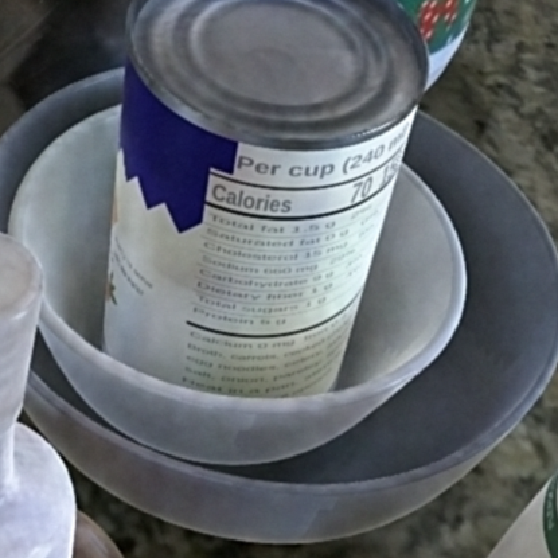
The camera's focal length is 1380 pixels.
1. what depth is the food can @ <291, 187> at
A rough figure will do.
roughly 13 in
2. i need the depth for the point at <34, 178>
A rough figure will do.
roughly 15 in
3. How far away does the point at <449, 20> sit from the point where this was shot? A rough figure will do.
roughly 20 in
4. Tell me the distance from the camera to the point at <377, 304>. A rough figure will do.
roughly 17 in
